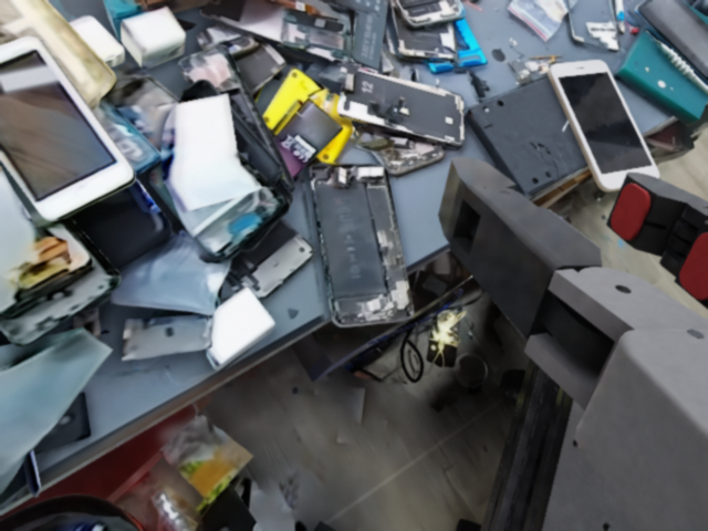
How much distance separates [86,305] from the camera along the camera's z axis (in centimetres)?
37.8

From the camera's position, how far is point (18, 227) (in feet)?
1.234

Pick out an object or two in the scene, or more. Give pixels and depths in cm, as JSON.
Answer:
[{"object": "black rounded rectangular case", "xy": [208, 226], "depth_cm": 43.2}, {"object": "disassembled phone", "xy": [436, 114], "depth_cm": 55.4}, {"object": "folded white paper", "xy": [190, 179], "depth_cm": 43.2}, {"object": "dark grey rectangular panel", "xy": [540, 148], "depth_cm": 56.2}, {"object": "white phone", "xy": [52, 127], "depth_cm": 40.5}]

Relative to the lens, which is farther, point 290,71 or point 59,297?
point 290,71

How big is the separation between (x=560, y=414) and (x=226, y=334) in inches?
25.89

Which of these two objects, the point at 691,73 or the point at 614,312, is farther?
the point at 691,73

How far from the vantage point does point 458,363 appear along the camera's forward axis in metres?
1.239

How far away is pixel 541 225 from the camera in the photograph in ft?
0.839

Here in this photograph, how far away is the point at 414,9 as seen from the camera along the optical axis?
1.925ft

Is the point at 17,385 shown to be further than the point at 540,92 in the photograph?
No

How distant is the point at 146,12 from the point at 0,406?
1.169ft

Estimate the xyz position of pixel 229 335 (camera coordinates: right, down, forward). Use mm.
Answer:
(-96, 54, 414)

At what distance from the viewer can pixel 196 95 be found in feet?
1.544

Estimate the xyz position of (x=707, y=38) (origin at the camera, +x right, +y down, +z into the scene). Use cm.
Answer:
(43.7, -28.1, 66.5)

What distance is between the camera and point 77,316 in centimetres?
39.9

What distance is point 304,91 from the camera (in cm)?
52.0

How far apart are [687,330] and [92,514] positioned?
2.602 feet

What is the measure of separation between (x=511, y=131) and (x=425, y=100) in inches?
3.78
